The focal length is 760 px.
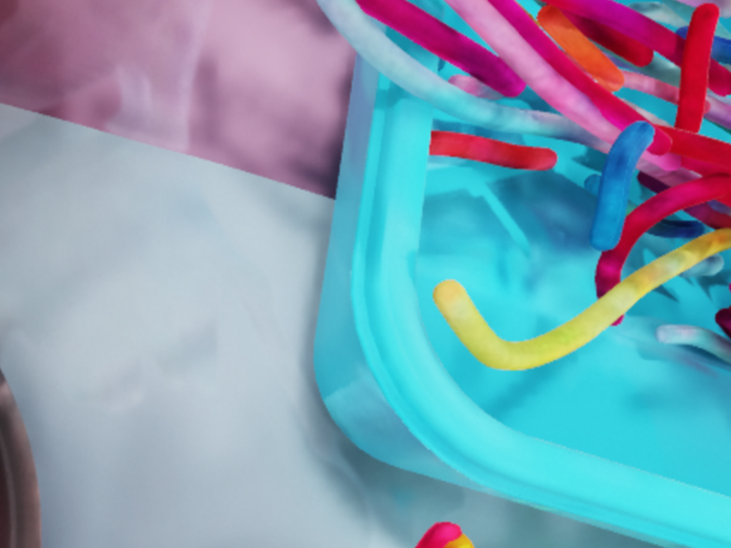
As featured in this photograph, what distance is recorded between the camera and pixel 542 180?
30.6cm

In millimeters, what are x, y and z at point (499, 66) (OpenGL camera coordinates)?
(30, 50, -207)

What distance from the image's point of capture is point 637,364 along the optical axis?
293 millimetres

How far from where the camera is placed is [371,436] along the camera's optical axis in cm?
21.5

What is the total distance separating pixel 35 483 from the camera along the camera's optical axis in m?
0.151

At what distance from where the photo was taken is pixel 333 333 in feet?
0.710

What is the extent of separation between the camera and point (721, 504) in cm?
19.7

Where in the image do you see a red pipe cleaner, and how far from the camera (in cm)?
(507, 157), 29.0 cm

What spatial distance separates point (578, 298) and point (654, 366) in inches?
1.43

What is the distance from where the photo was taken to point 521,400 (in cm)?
26.3

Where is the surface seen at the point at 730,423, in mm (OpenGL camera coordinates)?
(125, -56, -304)

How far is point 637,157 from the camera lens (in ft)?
0.618

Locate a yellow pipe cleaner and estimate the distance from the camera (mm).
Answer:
[487, 350], 179 mm

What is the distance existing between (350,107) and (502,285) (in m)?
0.080

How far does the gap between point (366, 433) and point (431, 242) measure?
0.080 m
